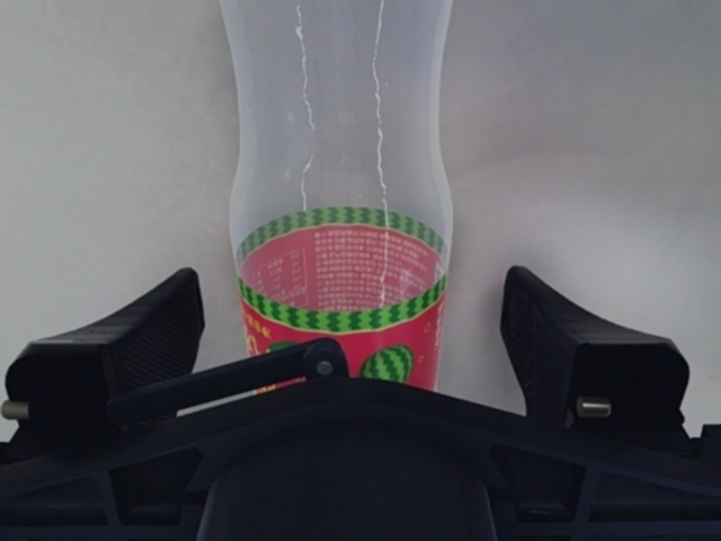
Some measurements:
Operator: What distance is point [17, 5] from the camera at?
Robot: approximately 20.3 centimetres
Operator: What distance is point [237, 118] from the camera at?
Robot: approximately 21.2 centimetres
Operator: What distance is point [551, 300] from the camera at?
Robot: approximately 17.4 centimetres
Operator: What distance is point [509, 239] from the camera at?
Robot: approximately 21.9 centimetres
Operator: What distance is point [631, 160] from the camera at?
Robot: approximately 20.0 centimetres
Operator: What distance is point [94, 496] from the camera at?
Robot: approximately 13.3 centimetres
